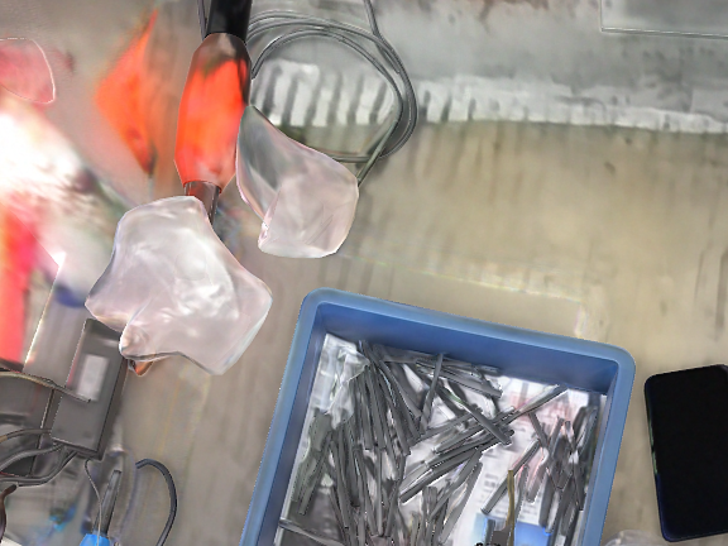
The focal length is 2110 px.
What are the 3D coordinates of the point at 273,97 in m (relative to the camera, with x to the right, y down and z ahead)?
(-0.084, -0.163, 1.962)

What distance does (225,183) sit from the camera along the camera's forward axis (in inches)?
75.29

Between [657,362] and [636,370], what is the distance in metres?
0.02

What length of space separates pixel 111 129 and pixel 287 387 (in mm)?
336

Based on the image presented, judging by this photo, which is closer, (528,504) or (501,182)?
(528,504)

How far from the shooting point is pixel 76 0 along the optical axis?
6.580ft

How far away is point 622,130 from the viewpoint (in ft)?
6.36

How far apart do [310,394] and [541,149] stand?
1.041 ft

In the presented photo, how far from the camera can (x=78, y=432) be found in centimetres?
182.0

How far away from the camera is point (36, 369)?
1.88 m

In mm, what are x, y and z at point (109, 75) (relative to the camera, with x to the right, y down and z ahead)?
(-239, -186, 1977)

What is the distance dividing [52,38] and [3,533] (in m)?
0.50

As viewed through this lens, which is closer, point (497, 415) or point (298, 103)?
point (497, 415)

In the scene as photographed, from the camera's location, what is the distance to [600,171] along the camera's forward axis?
75.80 inches

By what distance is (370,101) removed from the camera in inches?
77.07

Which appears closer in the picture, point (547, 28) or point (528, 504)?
point (528, 504)

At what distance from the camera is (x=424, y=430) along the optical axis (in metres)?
1.82
